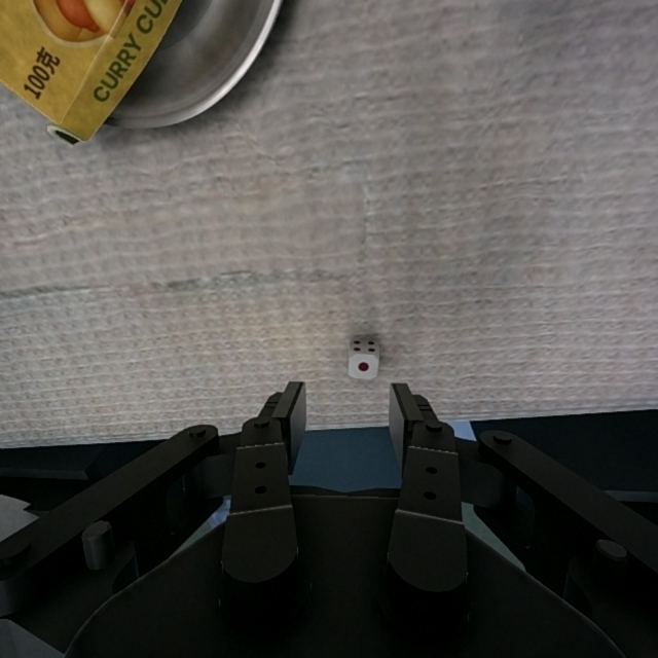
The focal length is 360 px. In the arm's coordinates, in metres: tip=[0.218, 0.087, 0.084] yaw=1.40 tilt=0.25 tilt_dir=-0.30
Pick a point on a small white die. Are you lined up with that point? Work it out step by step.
Small white die: pixel (359, 367)
Where the gripper would land: (350, 357)
Gap right in the picture ≈ 0.005 m
Gap up in the picture ≈ -0.005 m
Picture right, in the arm's axes = (cos(yaw), sin(yaw)) = (cos(1.40), sin(1.40)) = (0.170, 0.985)
Picture up, in the arm's axes = (-sin(yaw), cos(yaw)) = (-0.985, 0.170)
Move = gap right × picture right + gap up × picture up = 0.005 × (0.170, 0.985) + (-0.005) × (-0.985, 0.170) = (0.006, 0.004) m
New position = tip + move = (0.218, 0.087) + (0.006, 0.004) = (0.224, 0.091) m
Distance to move = √(0.006² + 0.004²) = 0.007 m
Lined up (within 0.02 m)? 0.007 < 0.02, so yes
